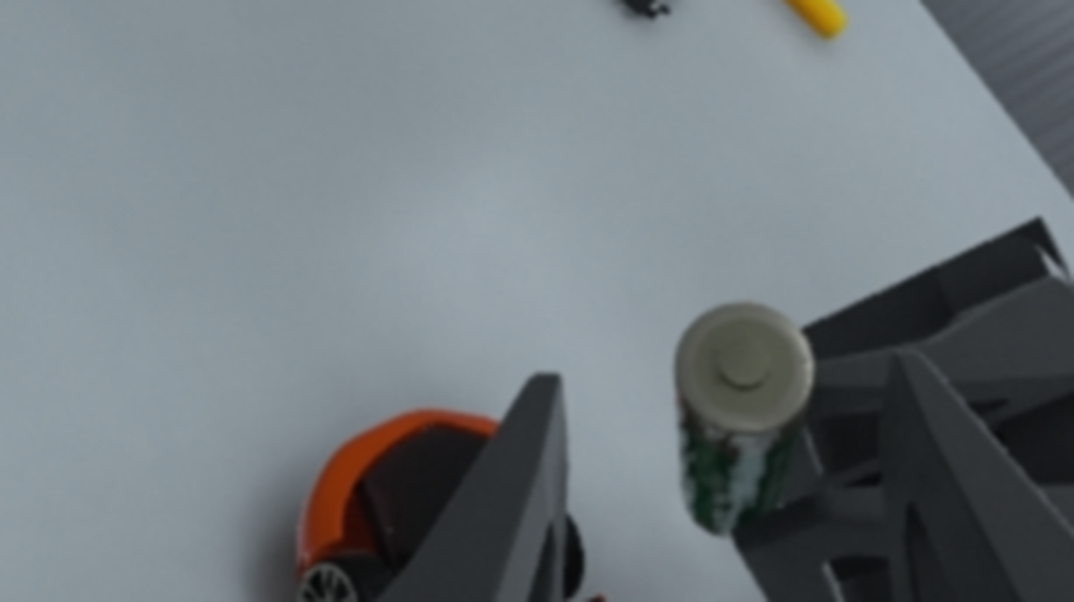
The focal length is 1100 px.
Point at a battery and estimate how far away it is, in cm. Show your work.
Location: (729, 418)
Edge pixels: (676, 420), (803, 420)
Size in the image = 803 - 676 = 127 px
Actual size ≈ 1.3 cm
Distance = focal length · actual size / size in the image = 1100 · 1.3 / 127 = 11.3 cm
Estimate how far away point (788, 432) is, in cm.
11.1
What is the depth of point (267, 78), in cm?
34.8
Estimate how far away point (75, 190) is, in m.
0.29
